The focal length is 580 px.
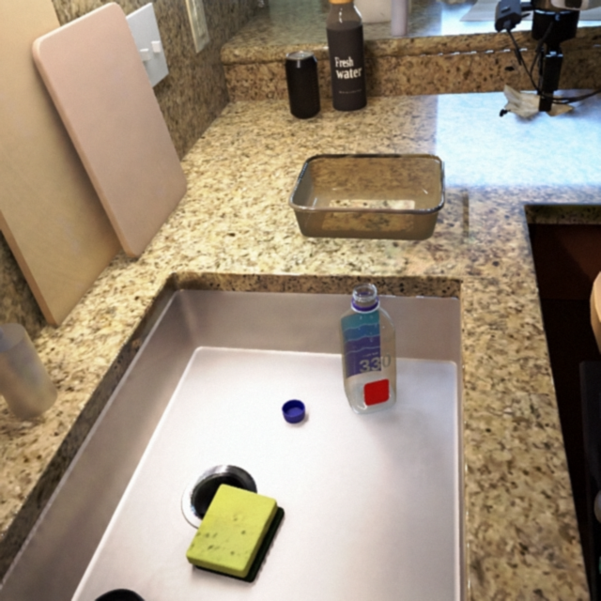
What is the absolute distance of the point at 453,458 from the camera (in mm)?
679

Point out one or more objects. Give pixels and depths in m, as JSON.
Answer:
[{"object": "black bottle", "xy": [352, 89], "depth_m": 1.182}, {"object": "sponge", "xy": [236, 521], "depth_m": 0.621}, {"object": "black drink can", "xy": [300, 69], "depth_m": 1.141}, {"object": "crumpled tissue", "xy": [520, 100], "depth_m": 1.123}, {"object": "glass dish", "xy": [424, 180], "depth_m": 0.896}, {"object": "large cutting board", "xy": [83, 62], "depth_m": 0.742}]

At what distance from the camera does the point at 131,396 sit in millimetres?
702

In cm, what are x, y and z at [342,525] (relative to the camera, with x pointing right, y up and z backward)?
(4.5, -24.2, -62.8)

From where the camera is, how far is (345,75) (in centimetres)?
116.6

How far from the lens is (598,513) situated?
0.44 meters

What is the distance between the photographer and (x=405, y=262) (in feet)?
2.50

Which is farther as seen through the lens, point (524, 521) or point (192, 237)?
point (192, 237)

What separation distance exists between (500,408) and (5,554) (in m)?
0.46

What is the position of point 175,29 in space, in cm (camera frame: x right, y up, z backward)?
(-22.7, 49.1, -105.9)

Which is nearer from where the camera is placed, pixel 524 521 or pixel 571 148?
pixel 524 521

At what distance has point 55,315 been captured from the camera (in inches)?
28.44

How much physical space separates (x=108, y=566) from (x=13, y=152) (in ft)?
1.51

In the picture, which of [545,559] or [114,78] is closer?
[545,559]

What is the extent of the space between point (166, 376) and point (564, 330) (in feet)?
2.22

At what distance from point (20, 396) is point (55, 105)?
348 mm

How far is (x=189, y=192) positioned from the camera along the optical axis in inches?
39.07

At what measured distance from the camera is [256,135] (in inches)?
45.87
